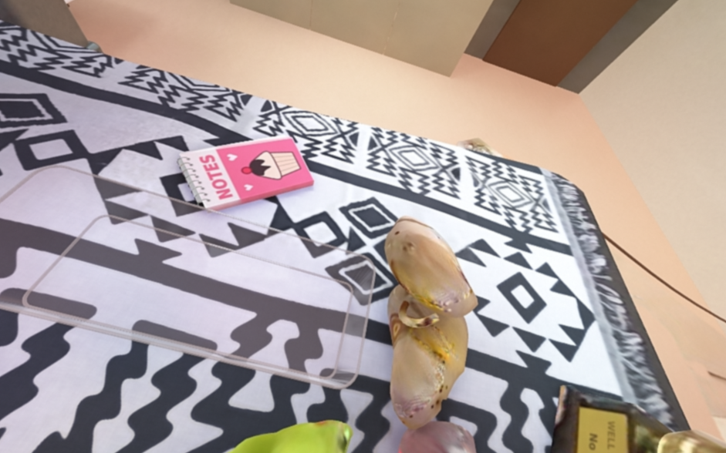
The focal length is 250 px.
* **viewer distance to the point at 447,291 (centimeters):** 18.0
* **point-to-point distance the point at 570,451–the glossy tan lumpy figurine at 429,358 (centimeters):** 17.1
* **the pink notebook at 234,178 depth (from camera) (centimeters):** 27.7
* **the clear plastic sheet at 266,306 distance from lens (centimeters):** 23.3
* **the glossy tan lumpy figurine at 429,358 camera depth (centimeters):** 19.2
* **distance between the pink notebook at 234,178 and the clear plastic sheet at 266,306 (centimeters):** 14.5
* **the point at 214,176 depth from viewpoint (centimeters):** 27.1
